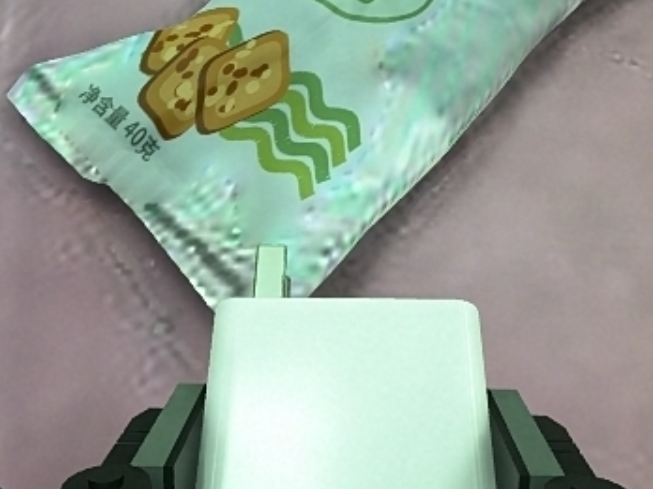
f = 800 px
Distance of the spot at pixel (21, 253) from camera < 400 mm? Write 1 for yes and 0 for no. 1
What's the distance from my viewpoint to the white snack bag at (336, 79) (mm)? approx. 227 mm
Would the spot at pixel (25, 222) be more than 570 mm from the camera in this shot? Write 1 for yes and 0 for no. 0
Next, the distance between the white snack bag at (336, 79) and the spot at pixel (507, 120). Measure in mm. approx. 65 mm
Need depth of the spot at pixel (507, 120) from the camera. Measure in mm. approx. 259 mm
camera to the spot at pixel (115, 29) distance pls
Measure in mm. approx. 271 mm
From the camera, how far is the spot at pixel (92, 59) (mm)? approx. 253 mm
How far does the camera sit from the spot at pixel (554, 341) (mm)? approx. 240 mm
